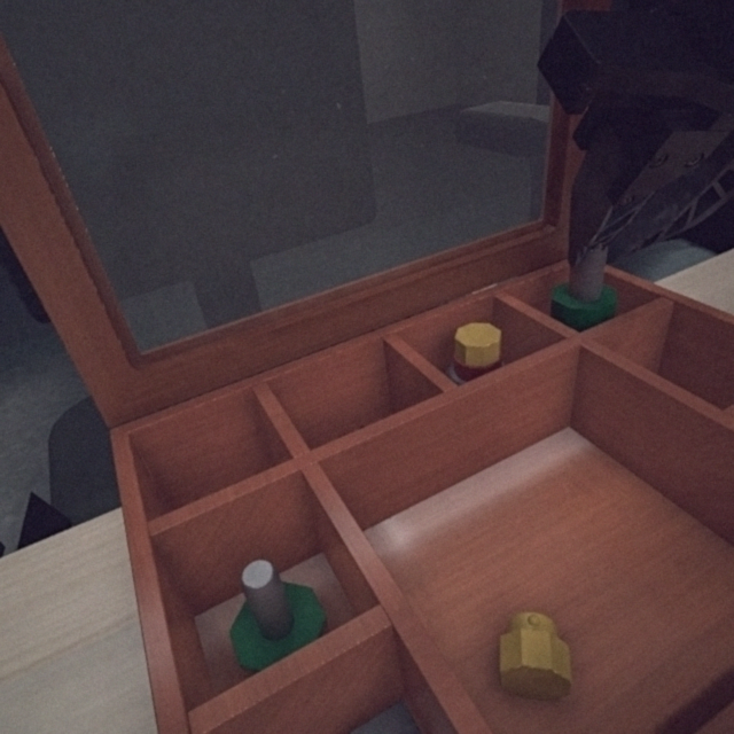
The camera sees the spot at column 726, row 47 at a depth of 6 inches.
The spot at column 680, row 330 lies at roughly 10 inches from the camera.
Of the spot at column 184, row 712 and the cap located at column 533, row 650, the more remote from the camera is the cap located at column 533, row 650.
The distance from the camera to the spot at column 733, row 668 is 6 inches.
